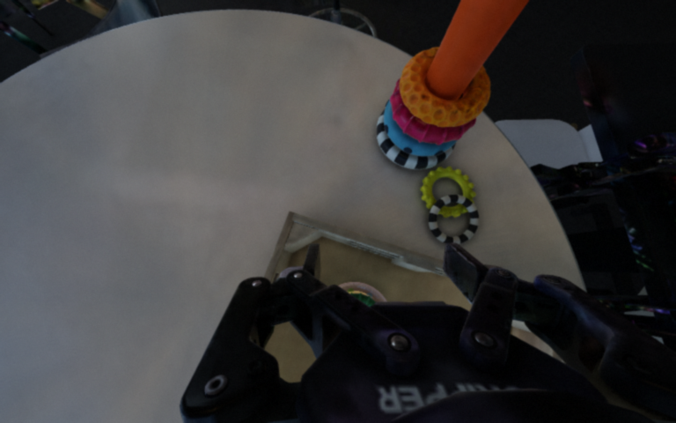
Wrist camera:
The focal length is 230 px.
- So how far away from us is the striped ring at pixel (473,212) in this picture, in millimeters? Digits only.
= 272
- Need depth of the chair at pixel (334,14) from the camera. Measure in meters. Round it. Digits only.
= 1.24
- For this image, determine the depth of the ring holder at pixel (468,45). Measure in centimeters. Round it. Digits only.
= 17
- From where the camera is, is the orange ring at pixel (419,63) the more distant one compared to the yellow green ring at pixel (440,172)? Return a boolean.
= False
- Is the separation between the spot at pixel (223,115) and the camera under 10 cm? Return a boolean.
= False
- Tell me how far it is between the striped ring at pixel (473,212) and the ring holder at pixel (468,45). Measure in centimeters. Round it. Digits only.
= 17
